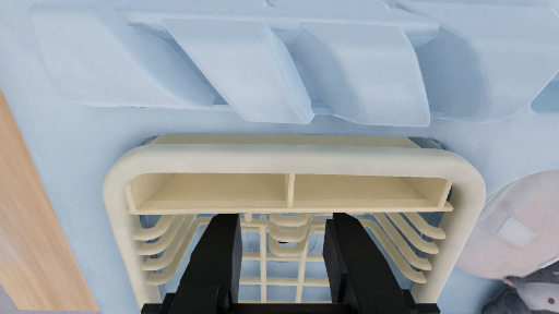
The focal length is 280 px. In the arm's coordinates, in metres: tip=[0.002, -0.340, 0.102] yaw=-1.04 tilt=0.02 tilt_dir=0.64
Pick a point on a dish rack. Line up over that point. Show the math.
Dish rack: pixel (203, 179)
Going straight down, the gripper lands at: (285, 185)
Offset right in the image ≈ -0.037 m
Offset up in the image ≈ 0.028 m
Image right, in the arm's axes = (cos(yaw), sin(yaw)) = (cos(-1.04), sin(-1.04)) = (0.506, -0.862)
Image up, in the arm's axes = (-sin(yaw), cos(yaw)) = (0.862, 0.506)
Move = offset right × image right + offset up × image up = -0.037 × (0.506, -0.862) + 0.028 × (0.862, 0.506) = (0.005, 0.046) m
Goal = tip + move = (0.002, -0.340) + (0.005, 0.046) = (0.007, -0.294) m
Length of the move = √(0.005² + 0.046²) = 0.046 m
Lined up to begin with (within 0.02 m)? 0.046 ≥ 0.02, so no
